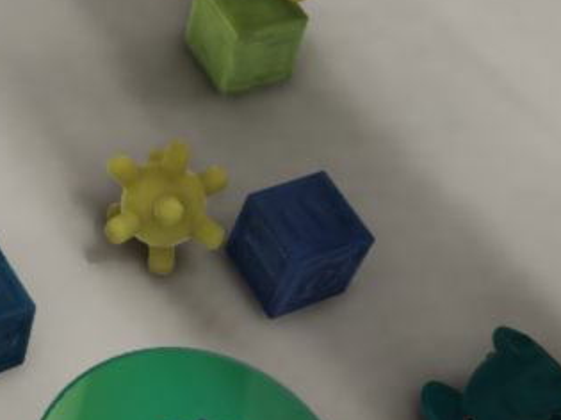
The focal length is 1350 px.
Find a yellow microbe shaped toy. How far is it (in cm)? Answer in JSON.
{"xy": [159, 203], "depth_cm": 73.2}
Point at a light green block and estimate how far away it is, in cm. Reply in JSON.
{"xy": [255, 36], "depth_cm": 84.1}
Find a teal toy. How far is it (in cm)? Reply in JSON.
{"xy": [520, 383], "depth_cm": 71.5}
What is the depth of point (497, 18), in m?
0.971
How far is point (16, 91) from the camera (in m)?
0.847
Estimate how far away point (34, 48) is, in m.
0.873
